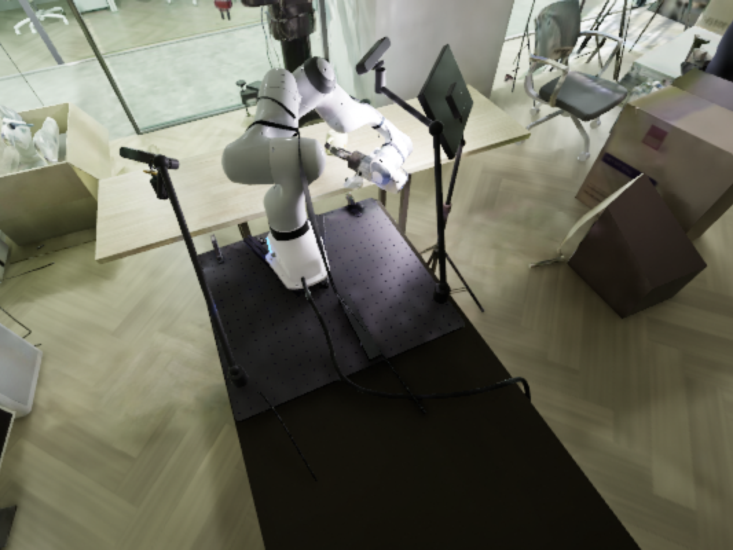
### How distant is the spot at pixel column 323, row 349 from the grey chair @ column 583, row 101? (Unit: metres) Digits only.
2.55

### Find which of the open carton @ column 29, row 191 and the grey chair @ column 583, row 101 lies farther from the camera.
grey chair

### Roughly how far is the open carton @ column 29, row 191 from the spot at pixel column 90, row 354 in the actual scene? (Unit: metres) Digits only.
1.06

